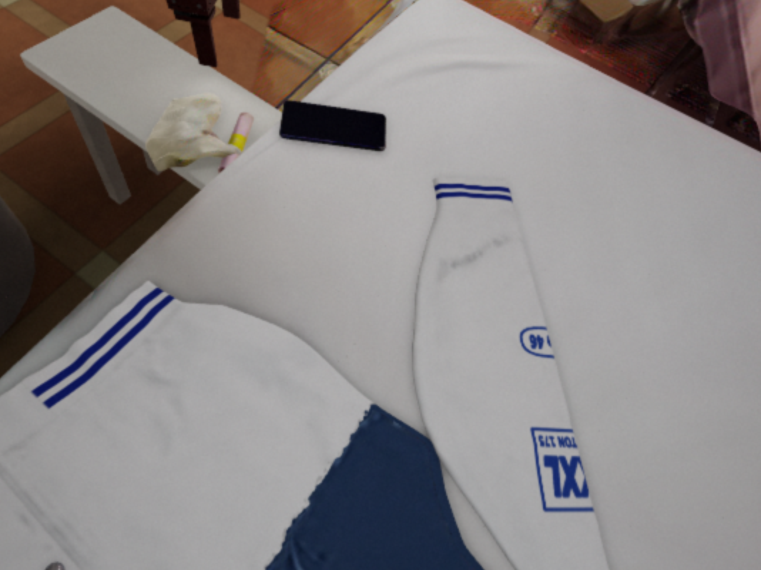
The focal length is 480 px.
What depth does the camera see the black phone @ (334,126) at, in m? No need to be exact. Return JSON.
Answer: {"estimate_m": 0.71}
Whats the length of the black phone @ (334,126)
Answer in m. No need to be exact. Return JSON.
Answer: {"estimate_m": 0.16}
